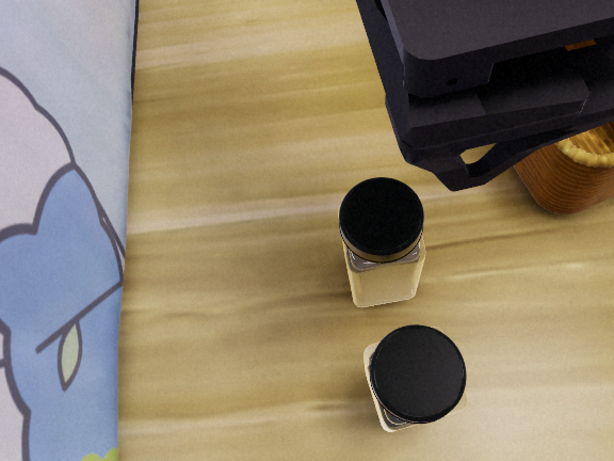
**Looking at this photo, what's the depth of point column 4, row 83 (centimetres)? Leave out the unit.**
30.0

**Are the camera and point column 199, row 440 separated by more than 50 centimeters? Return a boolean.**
False

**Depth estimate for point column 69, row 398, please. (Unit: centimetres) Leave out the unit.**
31.2

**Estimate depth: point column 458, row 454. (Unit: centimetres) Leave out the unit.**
32.4

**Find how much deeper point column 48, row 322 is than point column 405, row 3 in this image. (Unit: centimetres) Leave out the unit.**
18.6

